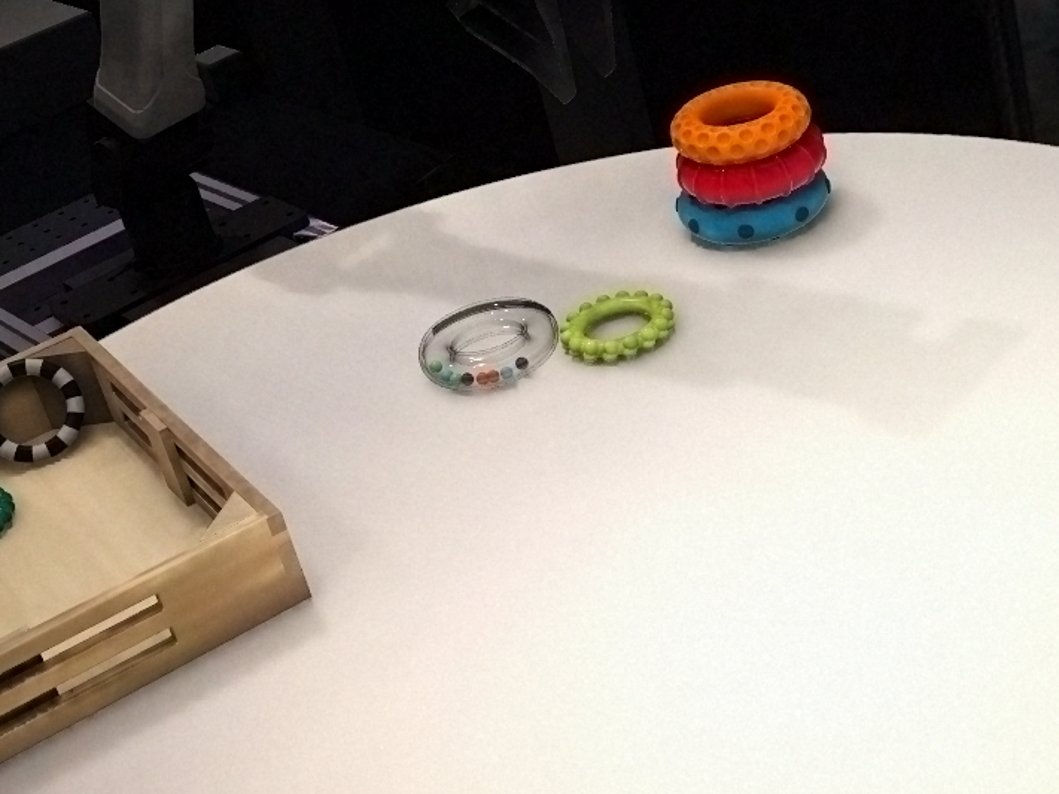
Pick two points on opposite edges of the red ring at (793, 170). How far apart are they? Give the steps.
Actual size ≈ 9.3 cm
Edge pixels: (680, 186), (826, 153)
Apparent size = √((826 - 680)² + (186 - 153)²) = 150 px
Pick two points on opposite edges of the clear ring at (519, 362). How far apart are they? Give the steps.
Actual size ≈ 8.2 cm
Edge pixels: (421, 366), (556, 321)
Apparent size = √((556 - 421)² + (366 - 321)²) = 142 px
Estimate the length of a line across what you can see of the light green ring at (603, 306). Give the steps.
Actual size ≈ 6.8 cm
Edge pixels: (560, 338), (674, 312)
Apparent size = √((674 - 560)² + (338 - 312)²) = 117 px
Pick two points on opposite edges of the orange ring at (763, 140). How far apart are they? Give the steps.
Actual size ≈ 8.7 cm
Edge pixels: (671, 139), (808, 105)
Apparent size = √((808 - 671)² + (139 - 105)²) = 141 px
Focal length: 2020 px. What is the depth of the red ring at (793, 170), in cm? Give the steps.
Distance from the camera = focal length × actual size / apparent size = 2020 × 9.3 / 150 = 125.2 cm
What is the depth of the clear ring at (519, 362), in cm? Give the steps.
Distance from the camera = focal length × actual size / apparent size = 2020 × 8.2 / 142 = 116.6 cm
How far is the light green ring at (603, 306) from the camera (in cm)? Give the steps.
Distance from the camera = focal length × actual size / apparent size = 2020 × 6.8 / 117 = 117.4 cm
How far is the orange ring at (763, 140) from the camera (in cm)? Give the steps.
Distance from the camera = focal length × actual size / apparent size = 2020 × 8.7 / 141 = 124.6 cm
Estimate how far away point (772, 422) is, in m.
1.073
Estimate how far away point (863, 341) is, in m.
1.128
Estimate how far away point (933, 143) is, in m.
1.336
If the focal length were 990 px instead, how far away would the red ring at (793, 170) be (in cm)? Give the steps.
Distance from the camera = focal length × actual size / apparent size = 990 × 9.3 / 150 = 61.4 cm
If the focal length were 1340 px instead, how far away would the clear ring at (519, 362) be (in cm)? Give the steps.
Distance from the camera = focal length × actual size / apparent size = 1340 × 8.2 / 142 = 77.4 cm
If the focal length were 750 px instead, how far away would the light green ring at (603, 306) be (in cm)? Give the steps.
Distance from the camera = focal length × actual size / apparent size = 750 × 6.8 / 117 = 43.6 cm
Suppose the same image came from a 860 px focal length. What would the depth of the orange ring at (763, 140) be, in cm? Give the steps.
Distance from the camera = focal length × actual size / apparent size = 860 × 8.7 / 141 = 53.1 cm
